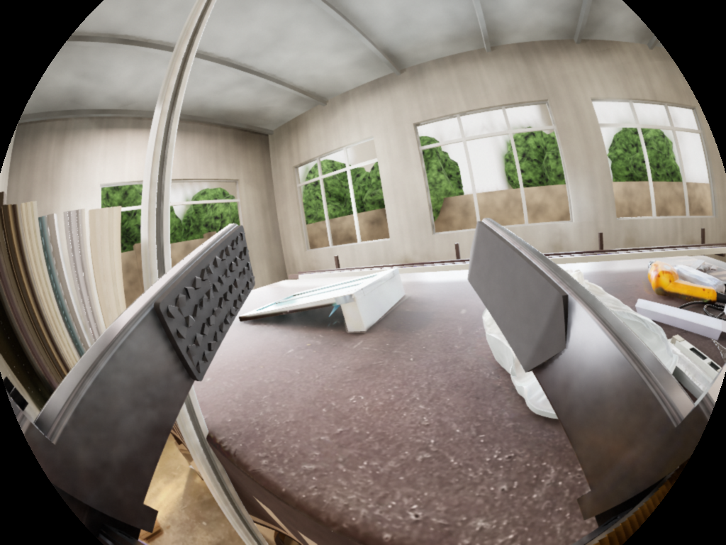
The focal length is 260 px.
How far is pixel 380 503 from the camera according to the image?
0.16m

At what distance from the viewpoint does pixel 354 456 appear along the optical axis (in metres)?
0.23

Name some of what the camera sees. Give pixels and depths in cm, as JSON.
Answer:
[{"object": "small white box", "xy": [375, 299], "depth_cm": 67.2}]

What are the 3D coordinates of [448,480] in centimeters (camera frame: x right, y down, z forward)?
(7.9, 19.2, 17.7)

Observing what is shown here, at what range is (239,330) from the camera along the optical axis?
29.04 inches

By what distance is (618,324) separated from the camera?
31 mm

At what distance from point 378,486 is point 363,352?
31.3cm

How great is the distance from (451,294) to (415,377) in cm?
47.8

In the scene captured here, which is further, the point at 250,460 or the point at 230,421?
the point at 230,421

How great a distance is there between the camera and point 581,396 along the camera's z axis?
0.116 ft

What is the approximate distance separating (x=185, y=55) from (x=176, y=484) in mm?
1773

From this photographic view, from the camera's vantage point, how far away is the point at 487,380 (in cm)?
32.1

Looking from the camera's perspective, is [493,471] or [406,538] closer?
[406,538]

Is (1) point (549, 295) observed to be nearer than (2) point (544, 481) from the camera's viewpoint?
Yes

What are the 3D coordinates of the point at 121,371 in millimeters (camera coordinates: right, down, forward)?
(-44, 18, 30)

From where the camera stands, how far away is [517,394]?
0.889 feet

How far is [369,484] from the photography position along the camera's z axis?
189 mm

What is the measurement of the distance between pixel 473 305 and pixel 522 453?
50.1cm
